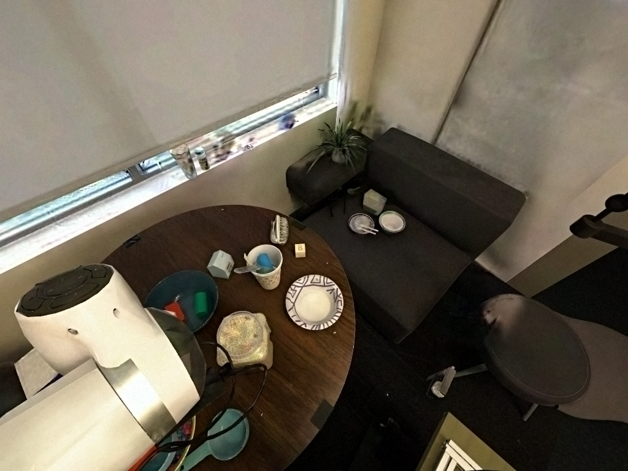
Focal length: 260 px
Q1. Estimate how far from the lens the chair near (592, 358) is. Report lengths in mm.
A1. 1237 millimetres.

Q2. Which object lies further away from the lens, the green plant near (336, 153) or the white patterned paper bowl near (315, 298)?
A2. The green plant.

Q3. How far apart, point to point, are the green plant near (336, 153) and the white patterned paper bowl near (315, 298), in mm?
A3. 1262 millimetres.

